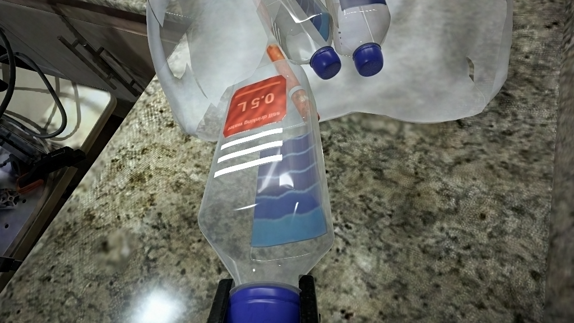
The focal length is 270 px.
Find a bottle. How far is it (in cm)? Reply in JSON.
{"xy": [254, 160], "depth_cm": 13.1}
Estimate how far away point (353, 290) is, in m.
0.242
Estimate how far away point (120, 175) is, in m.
0.316
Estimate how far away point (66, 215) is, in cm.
30.3
